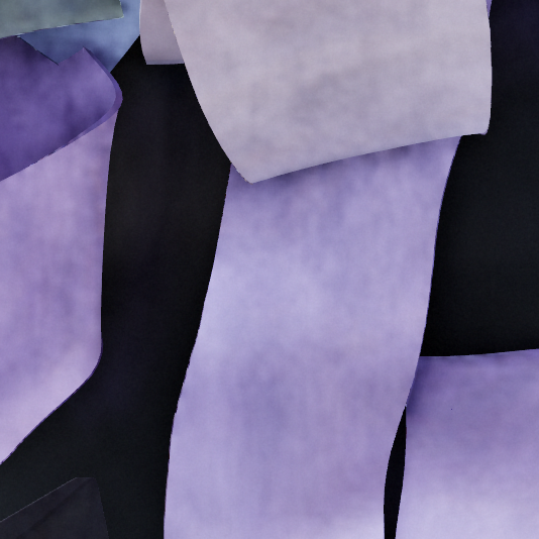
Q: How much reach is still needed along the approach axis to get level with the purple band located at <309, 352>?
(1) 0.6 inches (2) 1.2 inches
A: 2
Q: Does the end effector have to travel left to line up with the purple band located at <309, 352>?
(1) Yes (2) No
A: 1
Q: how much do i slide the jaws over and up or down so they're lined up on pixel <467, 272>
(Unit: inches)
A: right: 0.7 inches, then up: 0.5 inches
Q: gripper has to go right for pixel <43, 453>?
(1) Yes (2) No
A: 2
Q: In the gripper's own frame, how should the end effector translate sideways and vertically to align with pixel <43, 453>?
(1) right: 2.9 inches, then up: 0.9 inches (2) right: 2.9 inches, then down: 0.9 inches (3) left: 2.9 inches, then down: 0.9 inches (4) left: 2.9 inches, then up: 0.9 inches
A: 3
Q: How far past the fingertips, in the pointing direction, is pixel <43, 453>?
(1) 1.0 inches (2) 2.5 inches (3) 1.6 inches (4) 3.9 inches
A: 3
